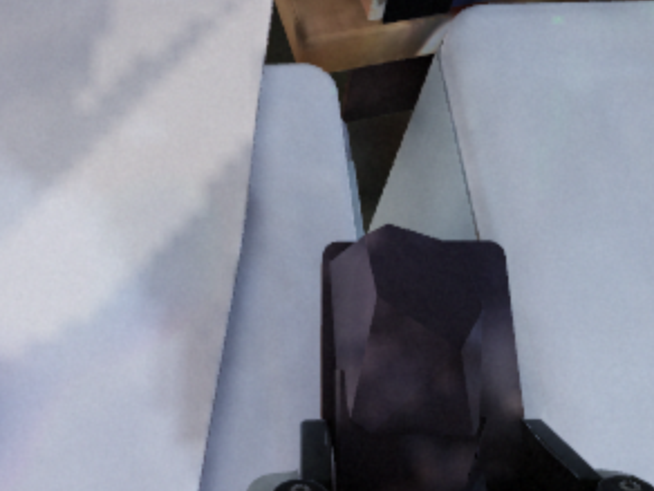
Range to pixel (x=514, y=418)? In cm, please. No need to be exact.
16
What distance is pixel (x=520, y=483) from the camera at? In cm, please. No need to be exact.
15
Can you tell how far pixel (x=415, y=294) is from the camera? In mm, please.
140
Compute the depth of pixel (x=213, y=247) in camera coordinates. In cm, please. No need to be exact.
24
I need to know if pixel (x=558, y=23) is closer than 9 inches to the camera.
no
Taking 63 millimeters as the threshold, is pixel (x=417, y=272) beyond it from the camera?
yes
